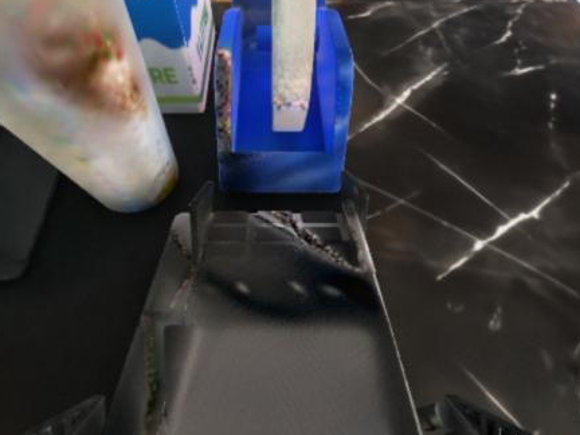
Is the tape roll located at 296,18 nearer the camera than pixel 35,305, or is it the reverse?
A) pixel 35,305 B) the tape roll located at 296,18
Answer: B) the tape roll located at 296,18
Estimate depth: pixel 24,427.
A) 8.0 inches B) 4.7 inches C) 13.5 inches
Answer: B) 4.7 inches
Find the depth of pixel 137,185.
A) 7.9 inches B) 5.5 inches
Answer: B) 5.5 inches
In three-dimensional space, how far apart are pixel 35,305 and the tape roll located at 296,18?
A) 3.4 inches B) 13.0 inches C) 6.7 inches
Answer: C) 6.7 inches
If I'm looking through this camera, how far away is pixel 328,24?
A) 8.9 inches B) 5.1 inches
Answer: B) 5.1 inches
